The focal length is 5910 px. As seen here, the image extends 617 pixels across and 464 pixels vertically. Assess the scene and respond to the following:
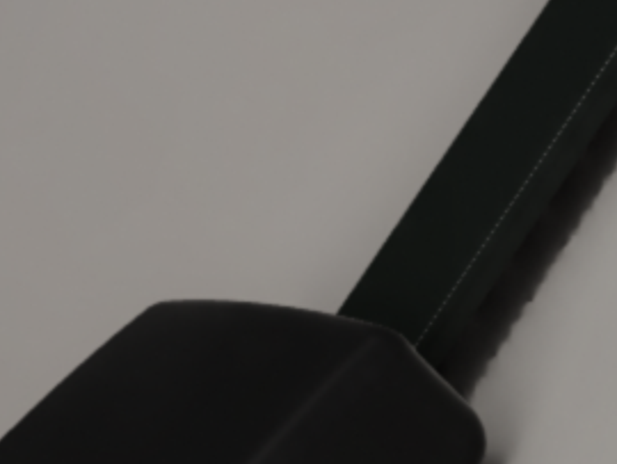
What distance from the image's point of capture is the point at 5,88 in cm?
74.1

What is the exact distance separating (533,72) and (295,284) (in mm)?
41

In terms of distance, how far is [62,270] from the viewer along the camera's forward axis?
0.70 meters

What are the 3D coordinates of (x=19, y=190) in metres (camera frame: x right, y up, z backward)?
(-0.035, 0.005, -0.722)

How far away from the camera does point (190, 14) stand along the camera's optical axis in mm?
722

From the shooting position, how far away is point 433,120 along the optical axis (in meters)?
0.67

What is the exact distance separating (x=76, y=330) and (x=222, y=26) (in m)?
0.05

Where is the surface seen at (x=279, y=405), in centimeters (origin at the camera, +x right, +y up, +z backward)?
(-0.3, -1.8, -60.0)

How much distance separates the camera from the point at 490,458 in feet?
2.03

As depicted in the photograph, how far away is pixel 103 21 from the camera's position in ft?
2.41

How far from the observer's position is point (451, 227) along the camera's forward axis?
2.080 ft

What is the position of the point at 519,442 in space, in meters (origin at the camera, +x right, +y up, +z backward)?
(0.022, -0.022, -0.617)

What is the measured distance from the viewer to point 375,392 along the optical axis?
1.977 ft

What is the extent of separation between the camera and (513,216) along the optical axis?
629 millimetres
